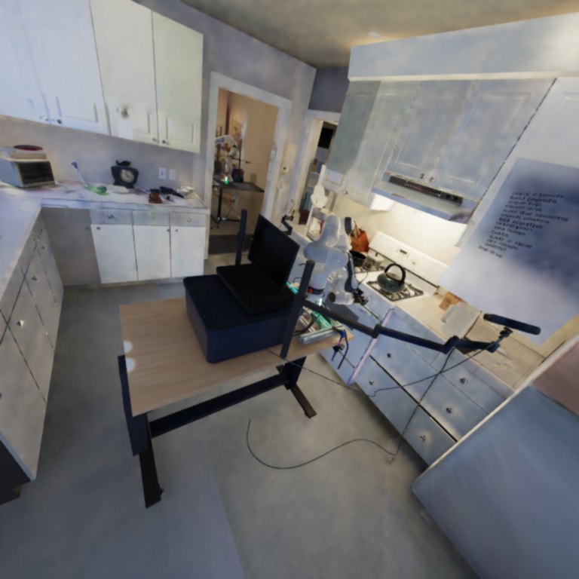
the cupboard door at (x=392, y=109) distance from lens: 1.92 metres.
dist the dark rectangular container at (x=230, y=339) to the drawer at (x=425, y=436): 1.55 metres.
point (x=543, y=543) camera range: 1.04 metres.
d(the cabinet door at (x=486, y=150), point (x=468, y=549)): 2.23 metres.
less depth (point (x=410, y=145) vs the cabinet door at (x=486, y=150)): The cabinet door at (x=486, y=150).
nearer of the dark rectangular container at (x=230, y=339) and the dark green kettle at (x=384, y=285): The dark rectangular container.
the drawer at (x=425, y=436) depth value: 1.66 metres.
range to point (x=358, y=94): 2.16 metres.
